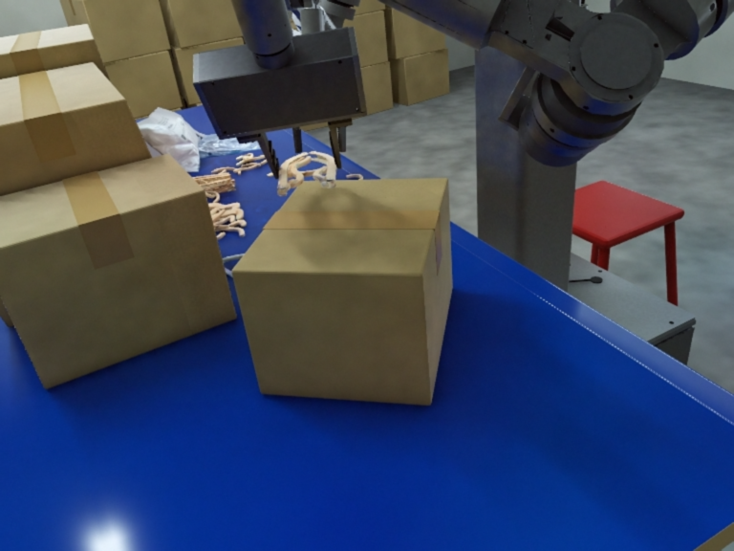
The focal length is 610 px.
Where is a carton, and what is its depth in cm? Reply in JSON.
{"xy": [141, 261], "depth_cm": 77.5}
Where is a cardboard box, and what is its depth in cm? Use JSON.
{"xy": [75, 112], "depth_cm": 84.8}
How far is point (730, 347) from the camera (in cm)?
185.4
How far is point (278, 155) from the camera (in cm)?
149.5
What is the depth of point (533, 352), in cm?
74.4
